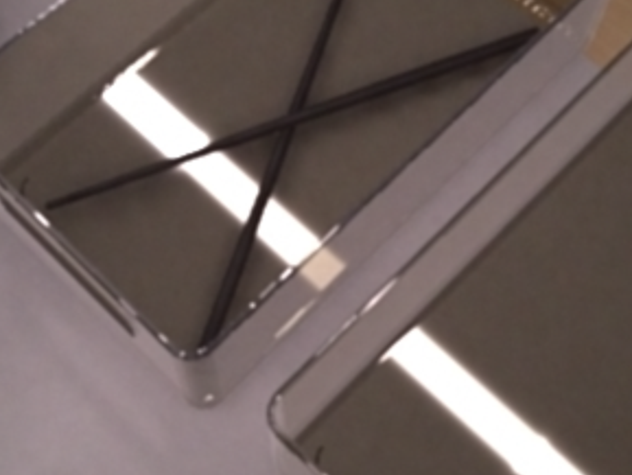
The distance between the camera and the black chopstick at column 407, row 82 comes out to 21 in.
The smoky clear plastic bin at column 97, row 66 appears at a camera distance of 21 in.
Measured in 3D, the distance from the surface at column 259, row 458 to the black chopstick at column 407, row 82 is 7 in.
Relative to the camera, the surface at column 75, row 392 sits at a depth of 19 in.
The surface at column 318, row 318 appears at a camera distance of 20 in.
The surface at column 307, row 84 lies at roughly 21 in from the camera.
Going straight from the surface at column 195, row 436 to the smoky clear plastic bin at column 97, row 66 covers 7 in.
